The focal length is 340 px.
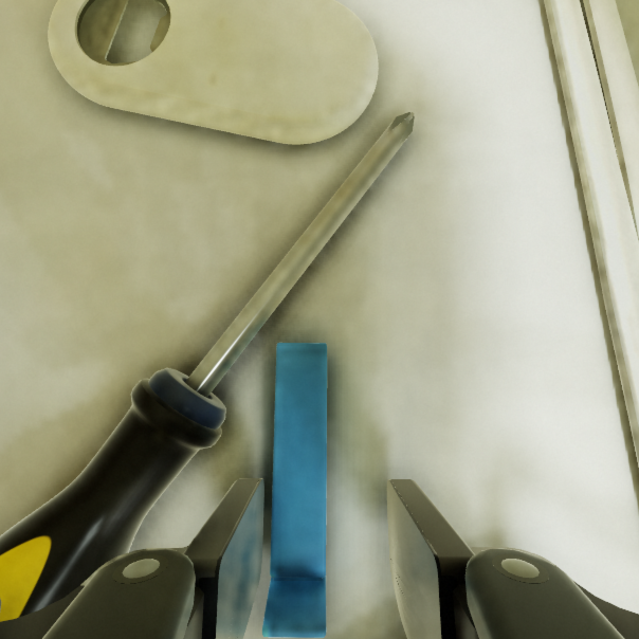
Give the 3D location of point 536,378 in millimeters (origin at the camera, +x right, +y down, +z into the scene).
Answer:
(61, 16, 95)

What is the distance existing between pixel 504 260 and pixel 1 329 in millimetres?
147

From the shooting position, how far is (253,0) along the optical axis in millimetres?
105

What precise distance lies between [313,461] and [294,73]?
0.357 feet

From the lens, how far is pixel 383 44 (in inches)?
4.45

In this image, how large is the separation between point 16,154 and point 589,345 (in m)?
0.18

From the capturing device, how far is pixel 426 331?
98 millimetres

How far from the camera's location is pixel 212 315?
9.9 centimetres

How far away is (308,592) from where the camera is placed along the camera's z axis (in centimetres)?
7.8

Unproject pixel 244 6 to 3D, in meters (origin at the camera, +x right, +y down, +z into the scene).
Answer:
(-0.023, -0.096, 0.105)

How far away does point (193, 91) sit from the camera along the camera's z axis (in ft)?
0.33

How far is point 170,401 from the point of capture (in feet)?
0.25

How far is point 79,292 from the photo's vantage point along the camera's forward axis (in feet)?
0.33

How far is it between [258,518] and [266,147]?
103mm

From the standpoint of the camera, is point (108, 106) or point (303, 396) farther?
point (108, 106)

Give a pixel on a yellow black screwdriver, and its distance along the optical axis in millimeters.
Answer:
[61, 549], 68 millimeters
